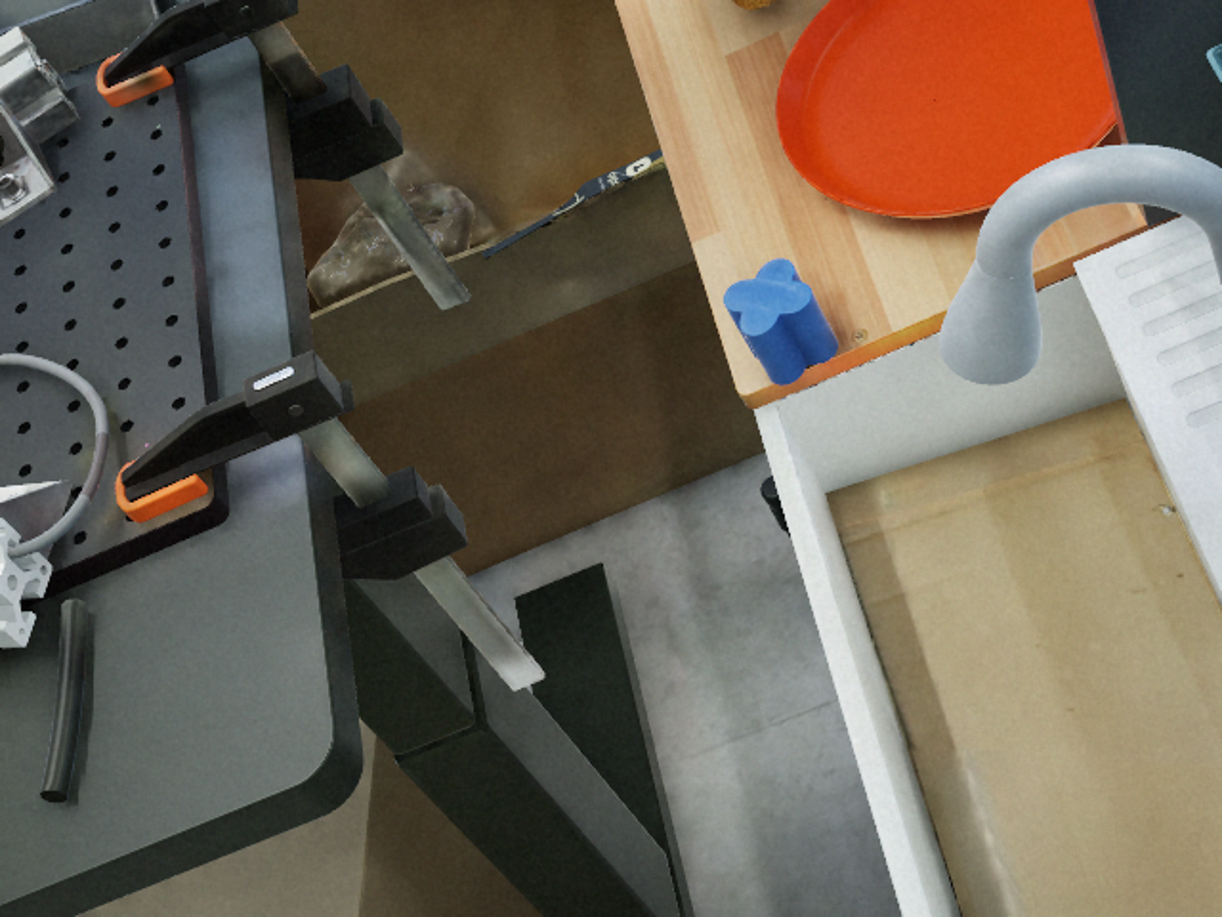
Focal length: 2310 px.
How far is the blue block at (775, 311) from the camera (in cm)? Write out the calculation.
Actual size ≈ 4.7 cm
Edge pixels: (755, 277), (807, 364)
Apparent size = sqrt((807 - 755)^2 + (364 - 277)^2) = 101 px
Distance from the camera = focal length * actual size / apparent size = 2310 * 4.7 / 101 = 107.5 cm
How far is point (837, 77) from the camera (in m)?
1.156
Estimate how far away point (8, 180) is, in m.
1.118
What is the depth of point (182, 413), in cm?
98.8
